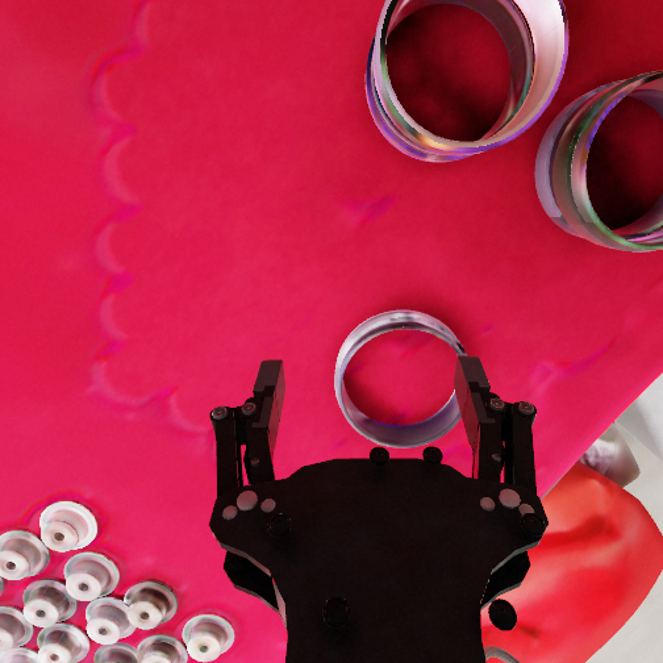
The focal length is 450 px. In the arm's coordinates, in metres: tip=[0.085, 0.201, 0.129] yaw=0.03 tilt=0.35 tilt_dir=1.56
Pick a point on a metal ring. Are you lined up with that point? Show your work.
Metal ring: at (401, 321)
Going straight down, the gripper lands at: (366, 340)
Offset right in the picture ≈ 0.019 m
Offset up in the picture ≈ 0.007 m
Picture right, in the arm's axes = (cos(yaw), sin(yaw)) = (cos(0.03), sin(0.03)) = (1.000, 0.030)
Picture up, in the arm's axes = (-sin(yaw), cos(yaw)) = (-0.030, 1.000)
Move = offset right * picture right + offset up * picture up = 0.019 * (1.000, 0.030) + 0.007 * (-0.030, 1.000) = (0.019, 0.008) m
Target = tip + move = (0.085, 0.201) + (0.019, 0.008) = (0.104, 0.209) m
Distance to move = sqrt(0.019^2 + 0.008^2) = 0.021 m
Lined up (within 0.02 m)? 0.021 >= 0.02, so no
